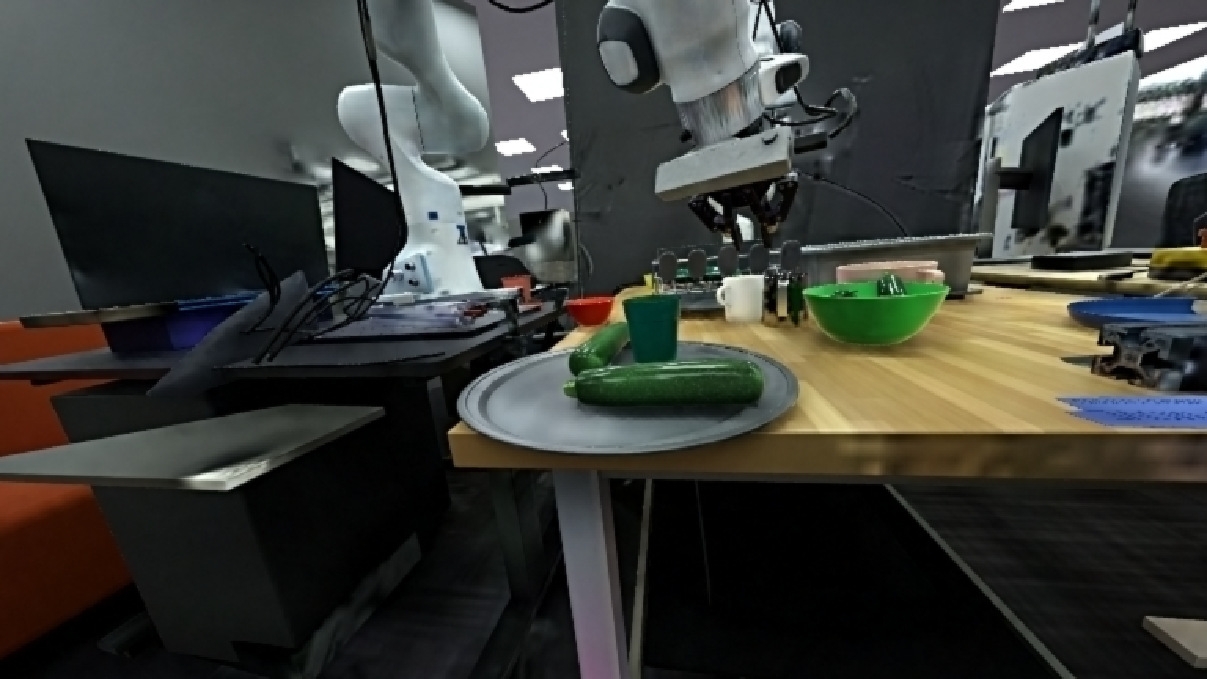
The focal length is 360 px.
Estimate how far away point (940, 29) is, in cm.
144.0
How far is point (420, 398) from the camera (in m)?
1.186
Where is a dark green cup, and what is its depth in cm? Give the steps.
Pixel: (643, 311)
Opposite edges: (628, 329), (678, 329)
Span in the image = 678 - 628 = 50 px
True span ≈ 6.3 cm
Distance = focal length * true span / span in the image = 360 * 6.3 / 50 = 45.4 cm
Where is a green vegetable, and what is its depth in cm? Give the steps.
Pixel: (734, 382)
Opposite edges: (564, 386), (765, 380)
Span in the image = sqrt((765 - 564)^2 + (386 - 380)^2) = 201 px
True span ≈ 18.0 cm
Distance = focal length * true span / span in the image = 360 * 18.0 / 201 = 32.2 cm
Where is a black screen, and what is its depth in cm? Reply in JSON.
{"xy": [157, 223], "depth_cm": 74.2}
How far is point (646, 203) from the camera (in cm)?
178.5
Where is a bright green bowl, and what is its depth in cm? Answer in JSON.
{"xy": [882, 313], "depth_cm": 41.8}
